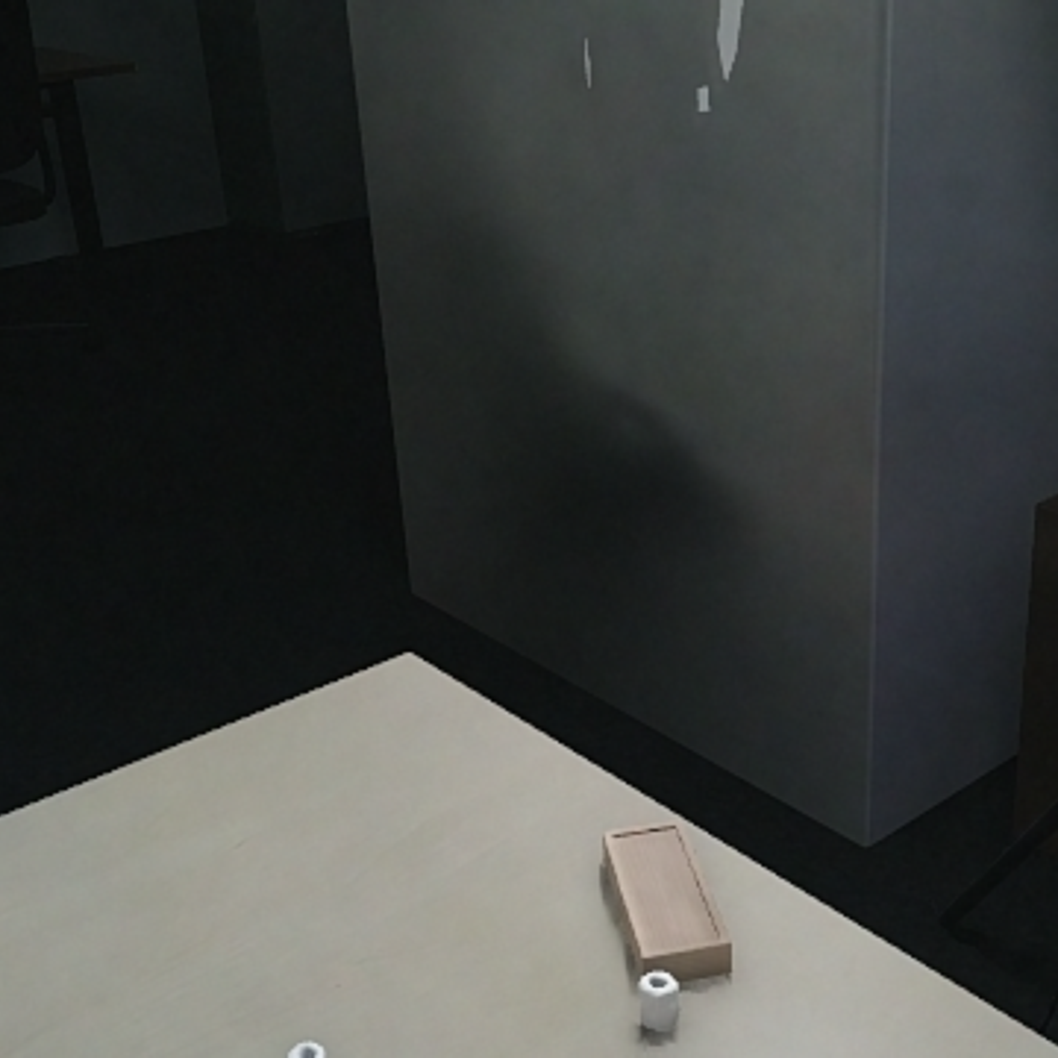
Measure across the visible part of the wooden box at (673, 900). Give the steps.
Real size ≈ 4.9 cm
Edges: (621, 916), (710, 889)
Apparent size = √((710 - 621)² + (916 - 889)²) = 93 px
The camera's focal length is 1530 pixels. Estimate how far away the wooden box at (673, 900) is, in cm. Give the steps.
Distance from the camera = focal length × real size / apparent size = 1530 × 4.9 / 93 = 80.6 cm
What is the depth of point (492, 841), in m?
0.891
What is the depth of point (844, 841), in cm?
213.3
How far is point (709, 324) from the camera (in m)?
2.030
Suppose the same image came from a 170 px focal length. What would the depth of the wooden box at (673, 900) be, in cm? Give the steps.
Distance from the camera = focal length × real size / apparent size = 170 × 4.9 / 93 = 9.0 cm
